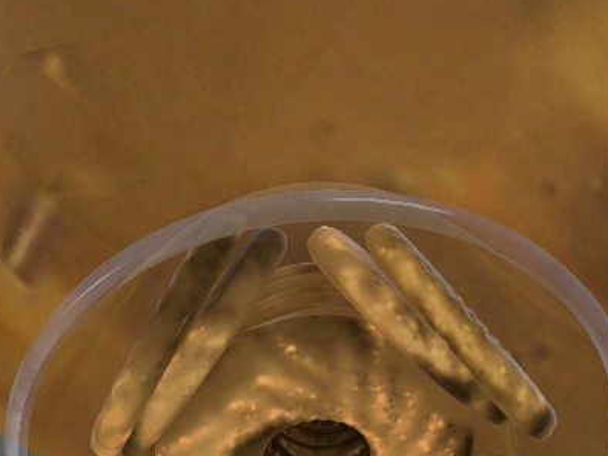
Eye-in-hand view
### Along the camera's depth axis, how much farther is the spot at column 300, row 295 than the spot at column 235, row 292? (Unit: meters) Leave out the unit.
0.026

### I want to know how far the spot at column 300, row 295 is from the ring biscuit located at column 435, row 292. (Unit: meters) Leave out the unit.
0.034

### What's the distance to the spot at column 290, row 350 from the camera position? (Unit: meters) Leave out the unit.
0.098

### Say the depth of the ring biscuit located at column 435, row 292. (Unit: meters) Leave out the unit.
0.094

